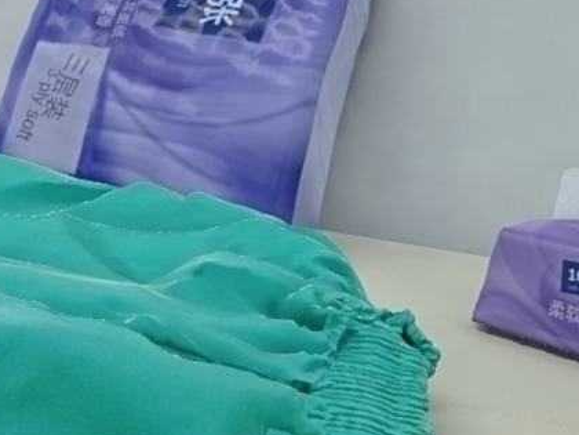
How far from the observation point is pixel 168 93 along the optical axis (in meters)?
0.561

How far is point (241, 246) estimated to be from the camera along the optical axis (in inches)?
10.64

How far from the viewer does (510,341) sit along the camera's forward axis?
404mm

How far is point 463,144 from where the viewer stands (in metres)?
0.677

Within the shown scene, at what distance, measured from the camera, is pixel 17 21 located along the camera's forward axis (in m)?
0.761

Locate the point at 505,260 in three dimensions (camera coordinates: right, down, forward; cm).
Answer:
(11.8, 2.4, 41.3)

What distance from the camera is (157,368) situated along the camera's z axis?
0.178m

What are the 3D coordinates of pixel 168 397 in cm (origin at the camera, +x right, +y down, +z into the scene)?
(-2.8, 4.2, 17.4)

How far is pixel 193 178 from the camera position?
0.541 metres

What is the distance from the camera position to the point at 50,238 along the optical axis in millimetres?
251

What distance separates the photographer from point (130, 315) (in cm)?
20.4
